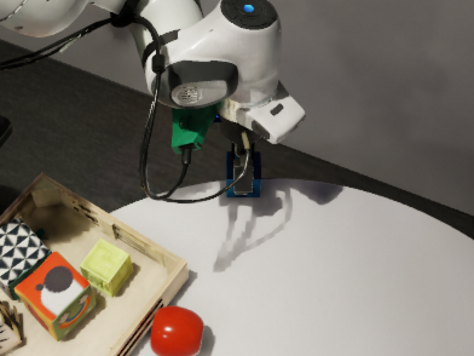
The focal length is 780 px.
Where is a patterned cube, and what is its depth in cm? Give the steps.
Position in the image: (50, 286)
Opposite edges: (34, 272), (81, 319)
Apparent span = √((81 − 34)² + (319 − 272)²) = 66 px
Physical span ≈ 9.9 cm
Depth = focal length × physical span ÷ apparent span = 780 × 9.9 ÷ 66 = 117.0 cm
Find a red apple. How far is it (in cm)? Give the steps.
Position in the image: (183, 326)
Opposite edges: (151, 330), (203, 337)
Apparent span = √((203 − 151)² + (337 − 330)²) = 52 px
Physical span ≈ 7.2 cm
Depth = focal length × physical span ÷ apparent span = 780 × 7.2 ÷ 52 = 108.0 cm
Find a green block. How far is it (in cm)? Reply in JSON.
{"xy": [99, 265], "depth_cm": 113.4}
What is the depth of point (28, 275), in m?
1.12
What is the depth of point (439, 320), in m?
1.14
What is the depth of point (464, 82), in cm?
171.1
